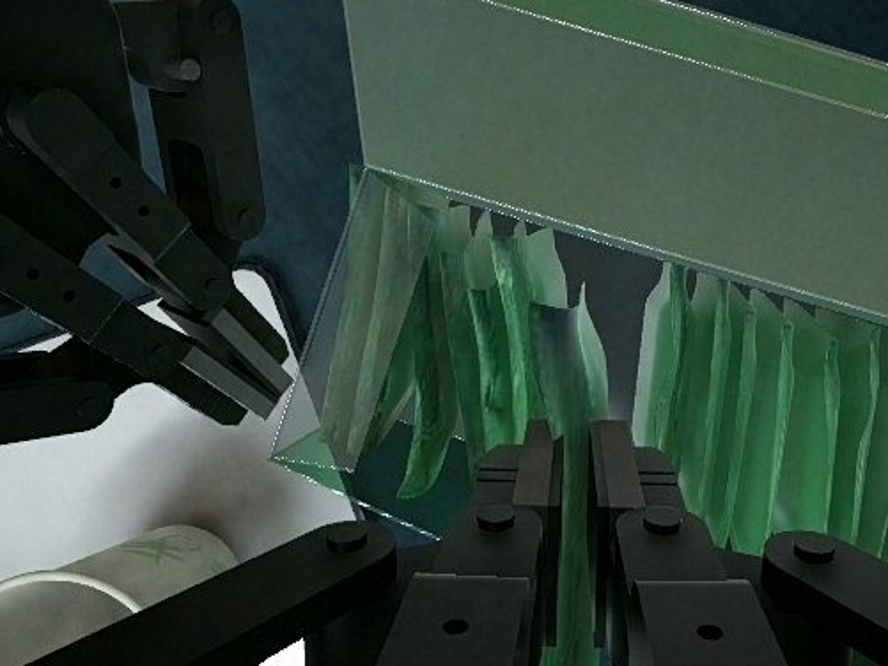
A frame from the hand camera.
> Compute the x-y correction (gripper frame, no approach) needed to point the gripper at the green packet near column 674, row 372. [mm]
Right: 31 mm, down: 16 mm.
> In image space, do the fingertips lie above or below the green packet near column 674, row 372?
Below.
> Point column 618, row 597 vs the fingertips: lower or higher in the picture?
Lower.
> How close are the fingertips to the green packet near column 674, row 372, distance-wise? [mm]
118 mm.
